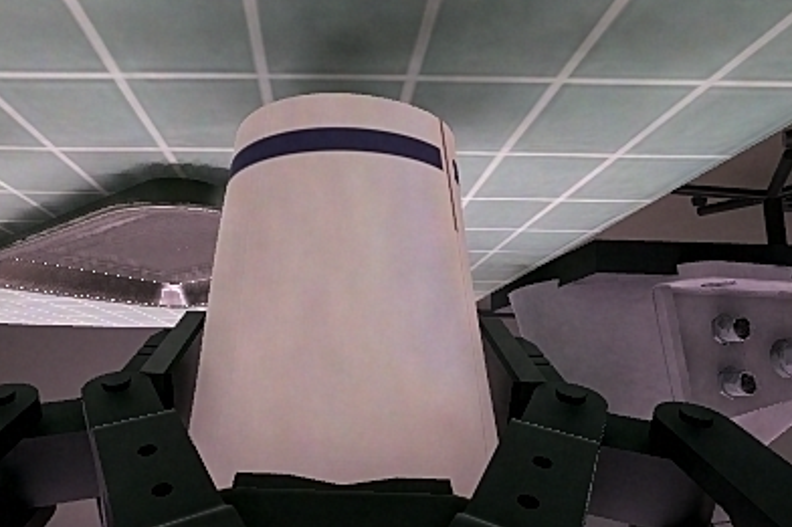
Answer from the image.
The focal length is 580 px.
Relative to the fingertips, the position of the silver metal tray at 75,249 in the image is higher.
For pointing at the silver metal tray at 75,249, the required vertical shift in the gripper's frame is down.
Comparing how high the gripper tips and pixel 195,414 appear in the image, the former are higher.
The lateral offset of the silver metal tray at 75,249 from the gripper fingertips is 15.7 cm left.
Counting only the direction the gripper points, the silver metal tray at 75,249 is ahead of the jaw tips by 19.2 cm.
